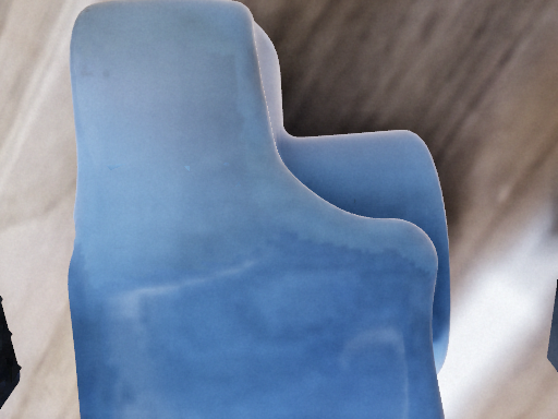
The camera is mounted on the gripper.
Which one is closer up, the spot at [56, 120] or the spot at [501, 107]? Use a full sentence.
Of the spot at [56, 120] and the spot at [501, 107], the camera is closer to the spot at [501, 107].

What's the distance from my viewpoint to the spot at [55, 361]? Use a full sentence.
The spot at [55, 361] lies at roughly 127mm from the camera.

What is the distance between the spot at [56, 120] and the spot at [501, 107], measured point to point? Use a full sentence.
Taking depth into account, the spot at [56, 120] and the spot at [501, 107] are 92mm apart.

